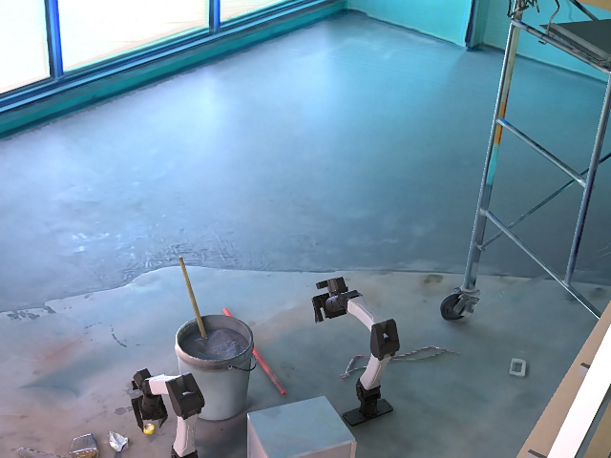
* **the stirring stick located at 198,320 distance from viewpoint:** 3.77 m
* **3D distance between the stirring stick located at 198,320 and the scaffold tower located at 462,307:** 1.23 m
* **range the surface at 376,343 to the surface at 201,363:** 0.64 m
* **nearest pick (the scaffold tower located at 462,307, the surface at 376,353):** the surface at 376,353
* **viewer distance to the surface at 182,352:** 3.60 m
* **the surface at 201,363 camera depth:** 3.58 m
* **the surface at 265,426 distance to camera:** 3.39 m
